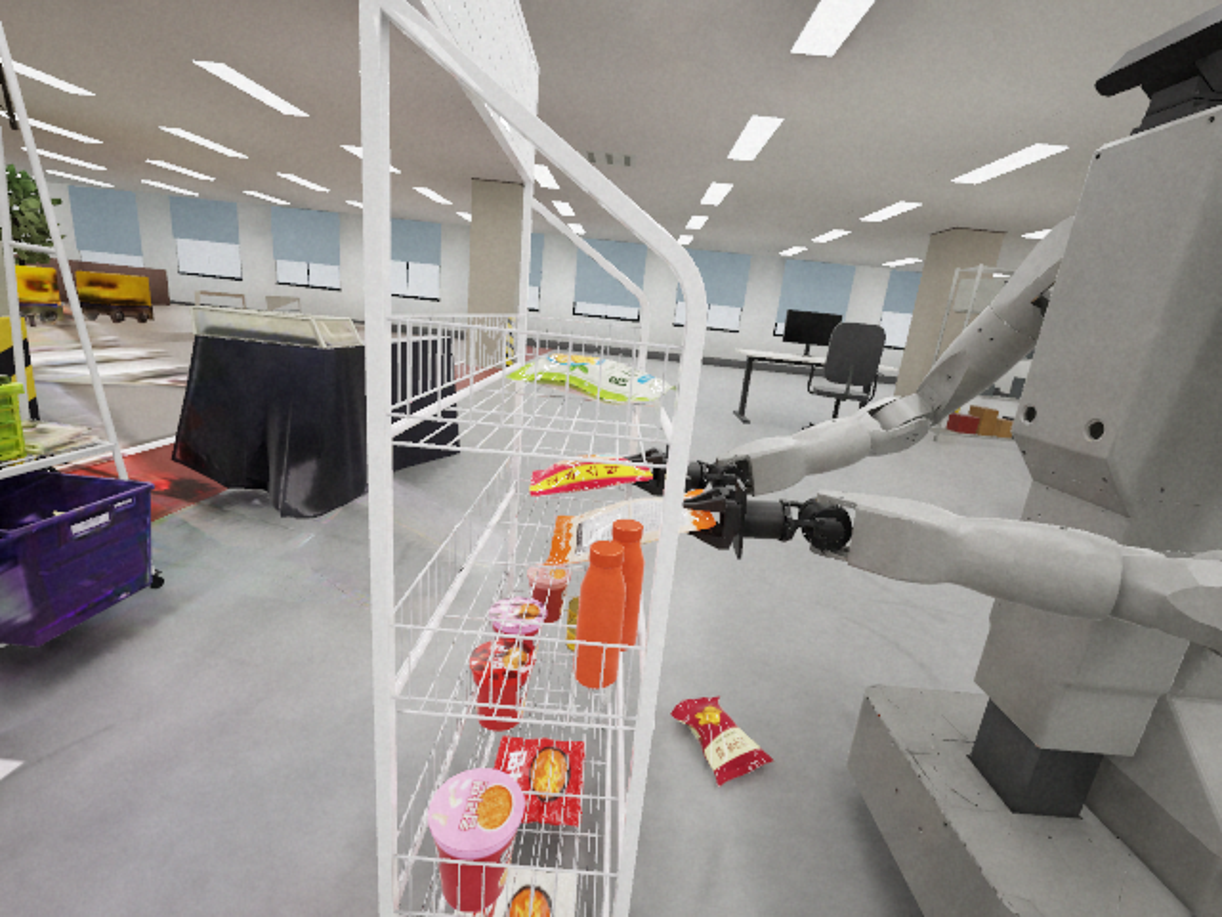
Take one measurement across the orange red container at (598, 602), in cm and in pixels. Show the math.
True size ≈ 4.7 cm
Edges: (578, 601), (624, 605)
Size in the image = √((624 - 578)² + (605 - 601)²) = 46 px
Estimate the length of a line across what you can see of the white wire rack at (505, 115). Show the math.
True size ≈ 26.0 cm
Edges: (368, 460), (689, 455)
Size in the image = √((689 - 368)² + (460 - 455)²) = 321 px
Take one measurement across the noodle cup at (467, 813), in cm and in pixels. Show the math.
True size ≈ 10.2 cm
Edges: (427, 810), (520, 818)
Size in the image = √((520 - 427)² + (818 - 810)²) = 93 px
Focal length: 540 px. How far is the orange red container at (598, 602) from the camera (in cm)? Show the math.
Depth = focal length · true size / size in the image = 540 · 4.7 / 46 = 55.2 cm
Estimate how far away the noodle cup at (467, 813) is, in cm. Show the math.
Depth = focal length · true size / size in the image = 540 · 10.2 / 93 = 59.2 cm
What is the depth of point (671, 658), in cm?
162.1
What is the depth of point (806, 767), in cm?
126.6
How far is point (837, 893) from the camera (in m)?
0.986
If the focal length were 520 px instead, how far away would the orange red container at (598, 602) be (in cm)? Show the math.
Depth = focal length · true size / size in the image = 520 · 4.7 / 46 = 53.1 cm
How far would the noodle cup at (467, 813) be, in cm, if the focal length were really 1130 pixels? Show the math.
Depth = focal length · true size / size in the image = 1130 · 10.2 / 93 = 123.9 cm
